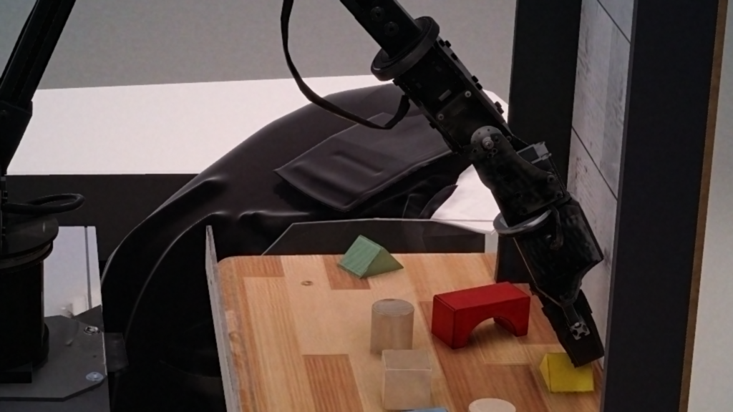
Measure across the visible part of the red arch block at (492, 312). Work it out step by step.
Physical size ≈ 6.8 cm
Opposite edges: (431, 324), (529, 306)
Size in the image = √((529 − 431)² + (324 − 306)²) = 100 px
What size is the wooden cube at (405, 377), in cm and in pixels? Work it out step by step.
Physical size ≈ 4.0 cm
Opposite edges: (405, 349), (405, 409)
Size in the image = 409 − 349 = 60 px
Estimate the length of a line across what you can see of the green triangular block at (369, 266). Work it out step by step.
Physical size ≈ 2.6 cm
Opposite edges: (363, 278), (381, 246)
Size in the image = √((381 − 363)² + (278 − 246)²) = 37 px
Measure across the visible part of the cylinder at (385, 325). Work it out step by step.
Physical size ≈ 2.8 cm
Opposite edges: (370, 325), (412, 327)
Size in the image = √((412 − 370)² + (327 − 325)²) = 42 px
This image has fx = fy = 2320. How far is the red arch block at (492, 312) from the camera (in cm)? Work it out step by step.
Distance = focal length × physical size / size in the image = 2320 × 6.8 / 100 = 157.8 cm
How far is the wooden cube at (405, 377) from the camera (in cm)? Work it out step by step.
Distance = focal length × physical size / size in the image = 2320 × 4.0 / 60 = 154.7 cm
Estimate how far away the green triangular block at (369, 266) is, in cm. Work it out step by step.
Distance = focal length × physical size / size in the image = 2320 × 2.6 / 37 = 163.0 cm
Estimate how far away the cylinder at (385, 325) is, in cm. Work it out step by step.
Distance = focal length × physical size / size in the image = 2320 × 2.8 / 42 = 154.7 cm
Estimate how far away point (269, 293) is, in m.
1.643
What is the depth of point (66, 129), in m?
2.087
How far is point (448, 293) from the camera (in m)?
1.581
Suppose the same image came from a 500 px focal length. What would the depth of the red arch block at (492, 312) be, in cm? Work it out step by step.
Distance = focal length × physical size / size in the image = 500 × 6.8 / 100 = 34.0 cm
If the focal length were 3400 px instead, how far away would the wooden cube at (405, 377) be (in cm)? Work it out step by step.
Distance = focal length × physical size / size in the image = 3400 × 4.0 / 60 = 226.7 cm
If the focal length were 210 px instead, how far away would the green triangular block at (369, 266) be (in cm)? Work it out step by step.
Distance = focal length × physical size / size in the image = 210 × 2.6 / 37 = 14.8 cm
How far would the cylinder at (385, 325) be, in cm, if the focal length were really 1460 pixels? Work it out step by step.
Distance = focal length × physical size / size in the image = 1460 × 2.8 / 42 = 97.3 cm
